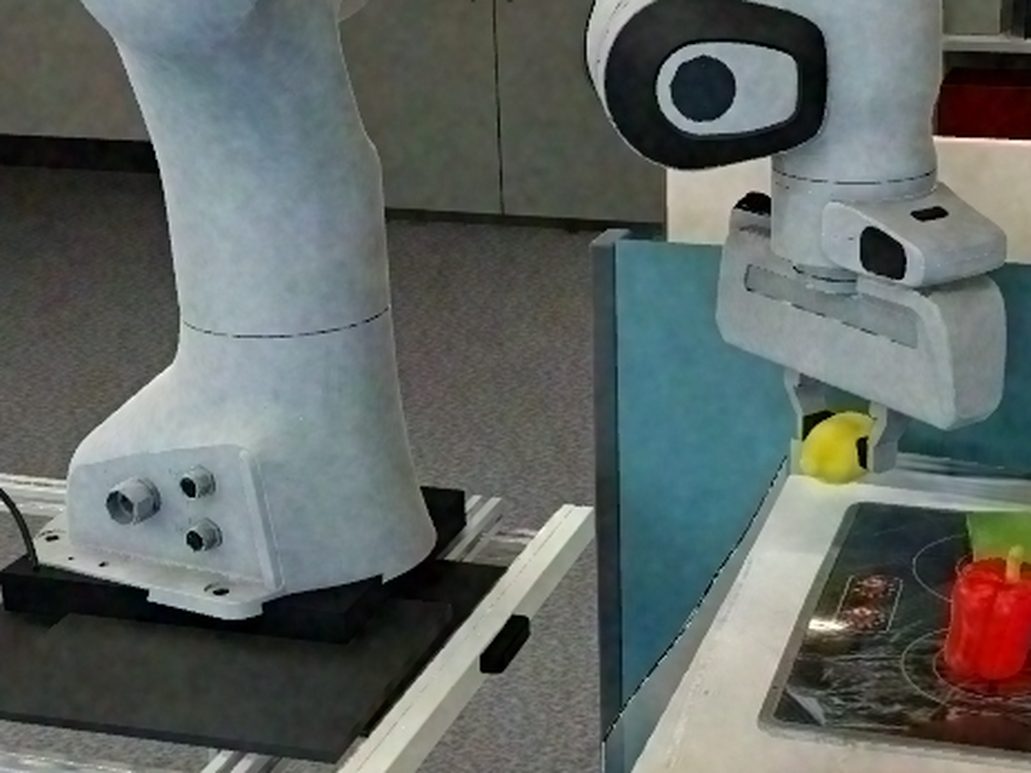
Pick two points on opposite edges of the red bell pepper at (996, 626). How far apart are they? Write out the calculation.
True span ≈ 5.9 cm
Endpoints: (988, 679), (1007, 558)
Apparent span = √((1007 − 988)² + (679 − 558)²) = 122 px
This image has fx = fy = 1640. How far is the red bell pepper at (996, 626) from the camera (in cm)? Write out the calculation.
Distance from the camera = focal length × true span ÷ apparent span = 1640 × 5.9 ÷ 122 = 79.3 cm
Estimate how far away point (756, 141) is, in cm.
81.3
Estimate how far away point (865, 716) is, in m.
0.758
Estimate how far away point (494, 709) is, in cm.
204.2
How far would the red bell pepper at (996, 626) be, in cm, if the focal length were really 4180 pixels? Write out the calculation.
Distance from the camera = focal length × true span ÷ apparent span = 4180 × 5.9 ÷ 122 = 202.1 cm
